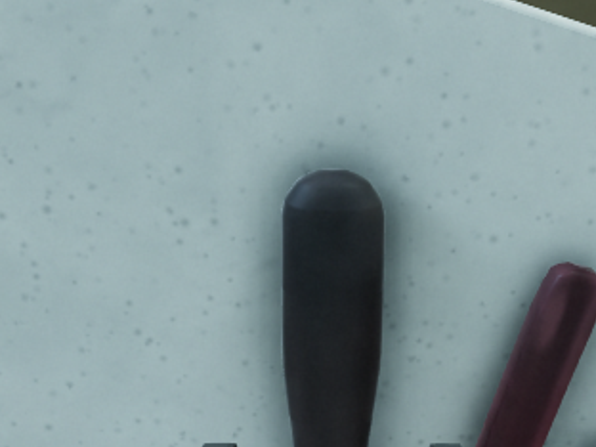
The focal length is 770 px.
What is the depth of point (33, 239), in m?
0.23
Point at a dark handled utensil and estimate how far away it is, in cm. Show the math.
Location: (327, 245)
Edge pixels: (280, 344), (382, 344)
Size in pixels = 382 - 280 = 102 px
Physical size: about 3.0 cm
Distance from the camera = focal length * physical size / size in pixels = 770 * 3.0 / 102 = 22.6 cm
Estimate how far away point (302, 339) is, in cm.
22.0
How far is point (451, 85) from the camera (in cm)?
21.0
